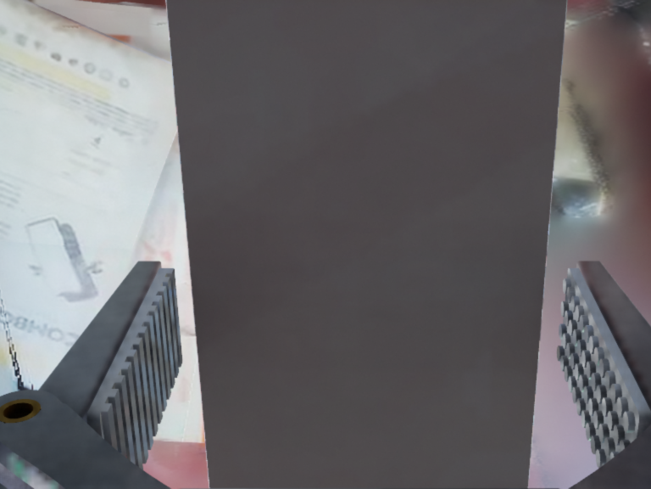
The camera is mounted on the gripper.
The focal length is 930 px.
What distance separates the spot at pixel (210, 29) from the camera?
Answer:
168 mm.
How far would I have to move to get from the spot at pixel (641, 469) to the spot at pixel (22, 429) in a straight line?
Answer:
82 mm.
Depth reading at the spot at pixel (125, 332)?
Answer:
163 mm.
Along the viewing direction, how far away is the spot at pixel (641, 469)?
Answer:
115 mm.
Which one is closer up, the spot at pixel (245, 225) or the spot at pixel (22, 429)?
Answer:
The spot at pixel (22, 429).
